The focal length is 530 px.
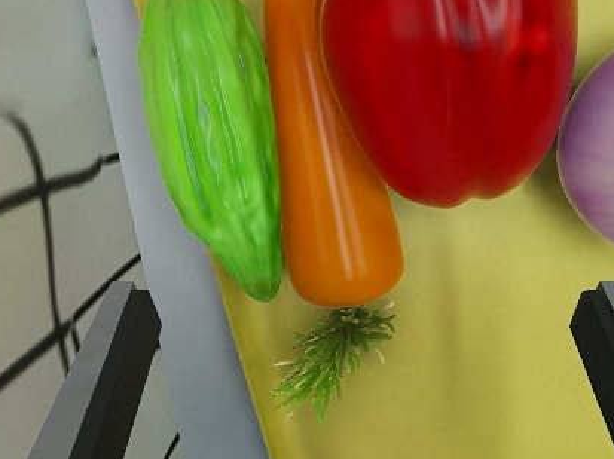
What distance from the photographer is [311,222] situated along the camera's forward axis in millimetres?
195

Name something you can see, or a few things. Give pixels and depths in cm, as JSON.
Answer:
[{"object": "red bell pepper", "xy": [448, 23], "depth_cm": 12.9}, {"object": "green bitter gourd", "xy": [211, 39], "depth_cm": 18.0}, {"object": "orange carrot", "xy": [362, 257], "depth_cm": 19.4}]

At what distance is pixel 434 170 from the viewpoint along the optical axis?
157 millimetres

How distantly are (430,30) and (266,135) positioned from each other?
0.08m

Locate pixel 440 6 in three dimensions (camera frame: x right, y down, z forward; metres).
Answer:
(0.034, -0.056, 0.128)

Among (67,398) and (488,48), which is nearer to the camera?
(67,398)

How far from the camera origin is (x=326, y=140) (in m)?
0.19

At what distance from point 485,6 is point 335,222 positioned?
0.09m

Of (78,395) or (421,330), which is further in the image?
(421,330)

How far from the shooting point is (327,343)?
217 mm

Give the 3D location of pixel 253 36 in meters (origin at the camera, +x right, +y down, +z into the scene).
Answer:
(-0.020, -0.072, 0.194)

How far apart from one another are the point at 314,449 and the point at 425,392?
0.06 m

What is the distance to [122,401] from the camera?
9.3 cm

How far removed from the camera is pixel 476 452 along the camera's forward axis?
25.9cm

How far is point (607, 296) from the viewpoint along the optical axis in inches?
3.77

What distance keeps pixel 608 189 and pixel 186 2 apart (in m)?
0.15

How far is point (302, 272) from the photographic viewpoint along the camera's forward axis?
202 mm

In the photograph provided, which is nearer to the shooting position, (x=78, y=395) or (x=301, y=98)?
(x=78, y=395)
